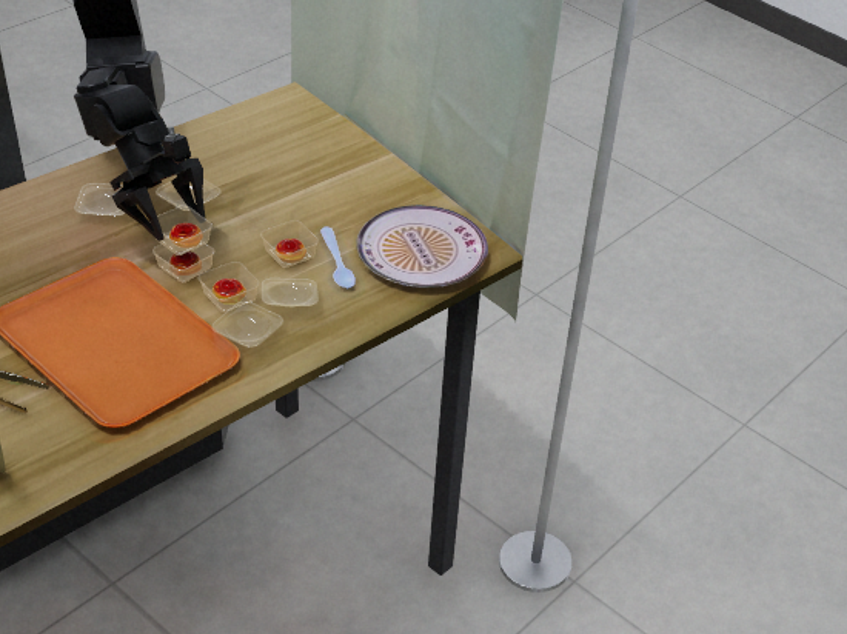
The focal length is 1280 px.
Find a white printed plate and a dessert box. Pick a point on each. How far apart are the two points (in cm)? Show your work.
White printed plate: at (393, 243), depth ≈ 193.7 cm
Dessert box: at (185, 217), depth ≈ 183.6 cm
Offset in the image plane ≈ 28.7 cm
Depth offset = 193.7 - 183.6 = 10.1 cm
Total distance = √(offset in the image plane² + depth offset²) = √(28.7² + 10.1²) = 30.4 cm
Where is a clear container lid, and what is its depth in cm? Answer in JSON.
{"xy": [245, 316], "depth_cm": 177.7}
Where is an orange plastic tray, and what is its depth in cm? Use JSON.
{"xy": [168, 348], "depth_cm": 172.2}
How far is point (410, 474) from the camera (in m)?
2.595
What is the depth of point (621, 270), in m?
3.160
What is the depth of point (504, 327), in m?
2.957
